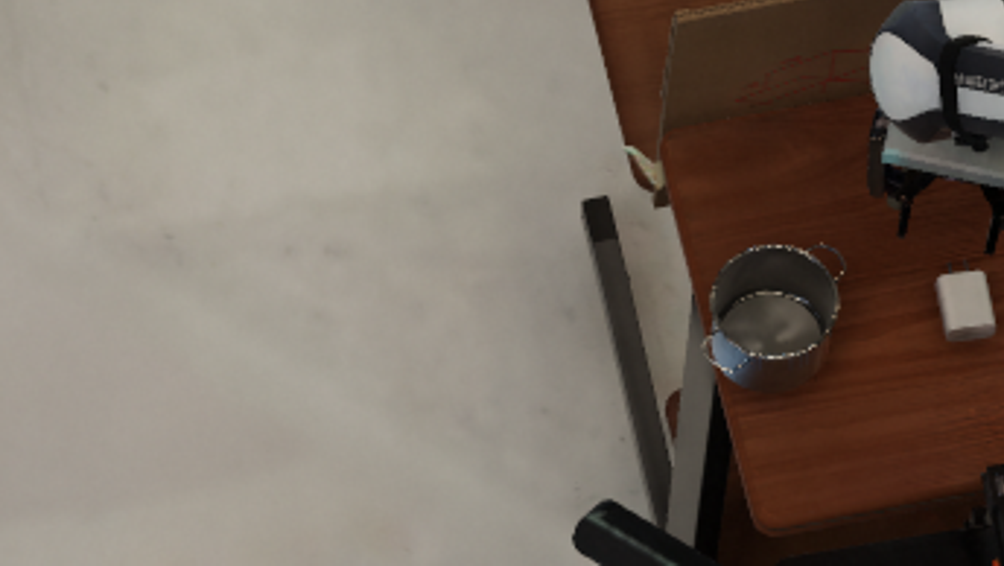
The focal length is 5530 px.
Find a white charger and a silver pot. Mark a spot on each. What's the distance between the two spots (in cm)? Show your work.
White charger: pixel (967, 296), depth ~ 421.9 cm
Silver pot: pixel (780, 301), depth ~ 423.8 cm
Offset across the image ~ 14.2 cm
Depth offset = 423.8 - 421.9 = 1.9 cm
Distance = sqrt(offset across the image**2 + depth offset**2) = sqrt(14.2**2 + 1.9**2) = 14.3 cm
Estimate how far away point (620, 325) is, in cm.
502.7
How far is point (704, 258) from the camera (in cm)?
425.9
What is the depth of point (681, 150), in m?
4.30
